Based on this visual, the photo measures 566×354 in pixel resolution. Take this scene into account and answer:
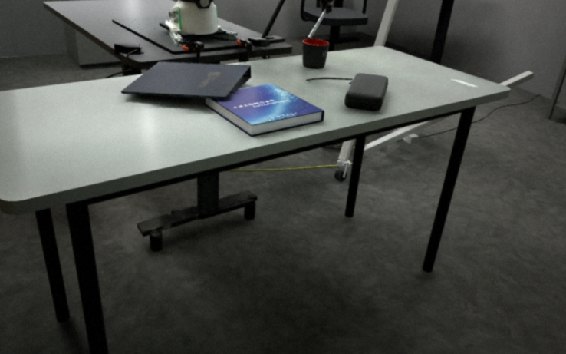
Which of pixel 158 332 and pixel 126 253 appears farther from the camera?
pixel 126 253

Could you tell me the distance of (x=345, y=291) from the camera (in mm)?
1804

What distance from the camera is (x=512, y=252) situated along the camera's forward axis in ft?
6.859

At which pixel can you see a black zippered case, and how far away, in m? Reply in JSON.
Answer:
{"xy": [366, 96], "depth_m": 1.330}

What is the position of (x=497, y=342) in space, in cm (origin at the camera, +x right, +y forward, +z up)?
(70.5, 163.1, -54.5)

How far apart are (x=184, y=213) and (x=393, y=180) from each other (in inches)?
45.04

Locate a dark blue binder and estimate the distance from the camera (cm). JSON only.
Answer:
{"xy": [171, 81], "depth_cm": 135.5}

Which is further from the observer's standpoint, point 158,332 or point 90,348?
point 158,332

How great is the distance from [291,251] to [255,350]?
529mm

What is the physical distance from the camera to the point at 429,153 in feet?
9.584

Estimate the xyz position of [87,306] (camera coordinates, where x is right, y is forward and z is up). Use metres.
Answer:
(-0.423, 1.075, -0.278)

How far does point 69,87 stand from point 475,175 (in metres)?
2.123

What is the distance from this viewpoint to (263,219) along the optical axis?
86.07 inches

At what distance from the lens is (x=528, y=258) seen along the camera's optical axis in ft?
6.757

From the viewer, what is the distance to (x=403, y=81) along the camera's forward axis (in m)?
1.618

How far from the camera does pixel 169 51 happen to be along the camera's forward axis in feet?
5.418

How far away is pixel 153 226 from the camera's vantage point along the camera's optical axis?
75.51 inches

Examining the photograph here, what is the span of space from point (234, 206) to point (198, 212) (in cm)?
15.5

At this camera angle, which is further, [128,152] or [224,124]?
[224,124]
